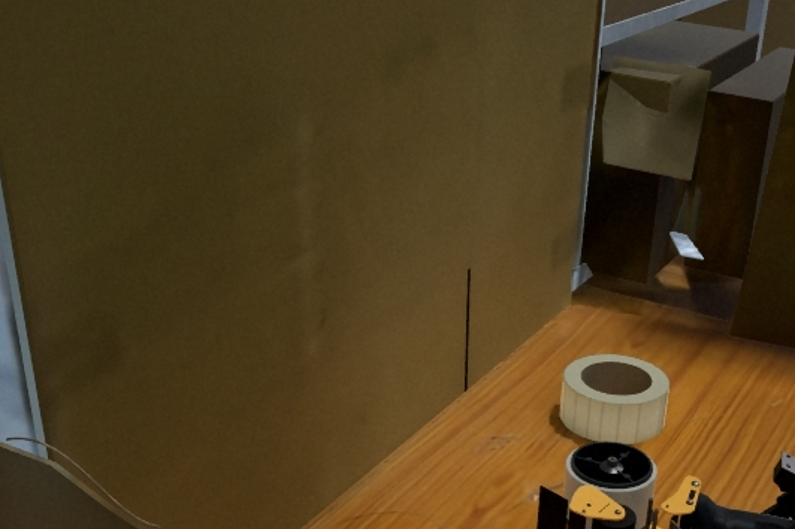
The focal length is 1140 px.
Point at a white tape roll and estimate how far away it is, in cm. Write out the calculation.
Location: (607, 384)
Opposite edges: (561, 395), (667, 401)
Apparent size = √((667 − 561)² + (401 − 395)²) = 106 px
Physical size ≈ 11.1 cm
Depth = focal length × physical size ÷ apparent size = 1140 × 11.1 ÷ 106 = 119.4 cm
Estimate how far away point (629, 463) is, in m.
1.078
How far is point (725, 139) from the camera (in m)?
1.526
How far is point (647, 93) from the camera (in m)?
1.447
